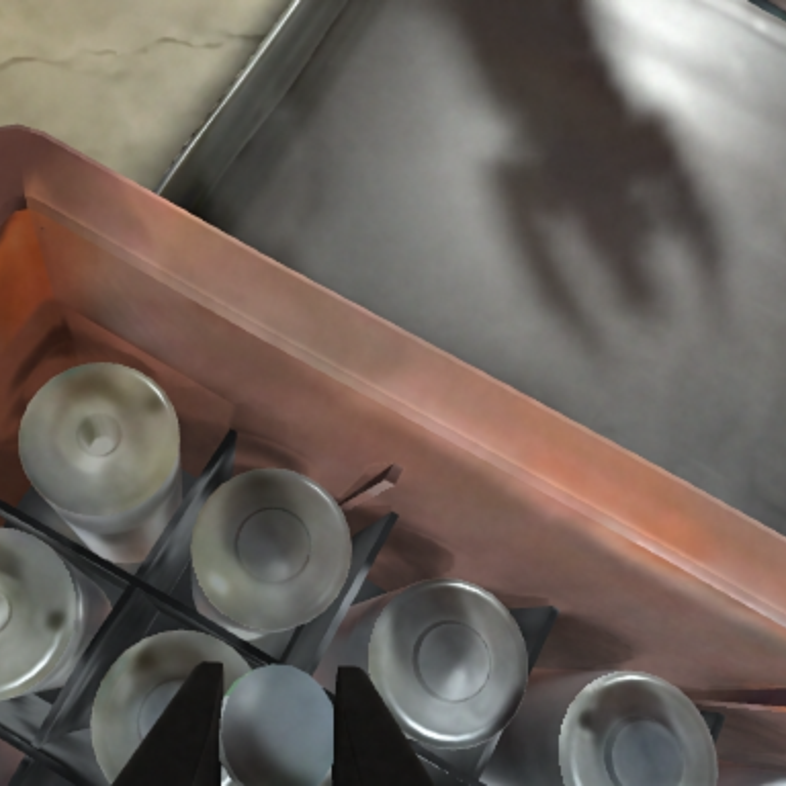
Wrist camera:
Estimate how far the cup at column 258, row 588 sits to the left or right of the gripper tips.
0.6cm to the left
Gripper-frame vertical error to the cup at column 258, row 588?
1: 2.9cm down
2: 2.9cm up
1: 2.9cm down
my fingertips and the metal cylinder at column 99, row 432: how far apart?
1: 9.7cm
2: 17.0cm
1: 9.7cm
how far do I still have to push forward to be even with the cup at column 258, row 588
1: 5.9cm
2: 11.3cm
1: 5.9cm
